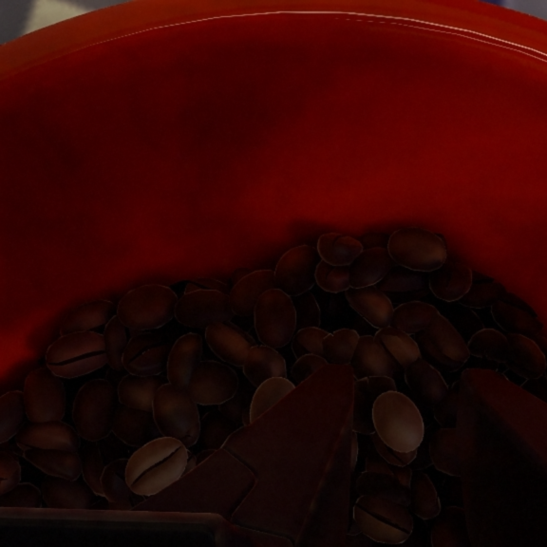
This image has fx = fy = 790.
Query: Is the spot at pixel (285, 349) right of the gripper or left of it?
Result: left
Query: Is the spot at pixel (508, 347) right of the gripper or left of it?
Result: right
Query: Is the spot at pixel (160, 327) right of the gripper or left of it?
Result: left
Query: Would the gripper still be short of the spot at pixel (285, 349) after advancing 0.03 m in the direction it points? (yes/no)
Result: no
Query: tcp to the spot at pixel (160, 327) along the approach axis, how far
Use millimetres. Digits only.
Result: 19
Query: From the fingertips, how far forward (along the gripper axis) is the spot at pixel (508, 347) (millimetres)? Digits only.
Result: 17
